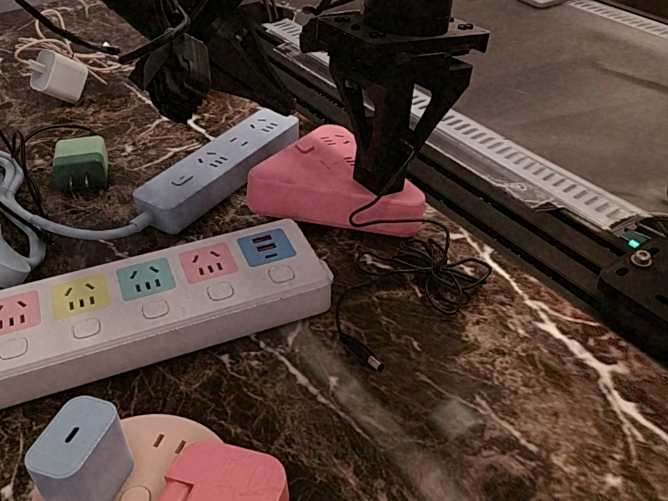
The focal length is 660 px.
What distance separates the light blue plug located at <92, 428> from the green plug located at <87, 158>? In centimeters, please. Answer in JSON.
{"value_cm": 32.5}
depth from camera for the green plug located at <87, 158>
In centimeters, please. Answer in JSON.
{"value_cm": 56.3}
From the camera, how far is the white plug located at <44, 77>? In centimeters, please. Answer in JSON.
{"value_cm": 66.0}
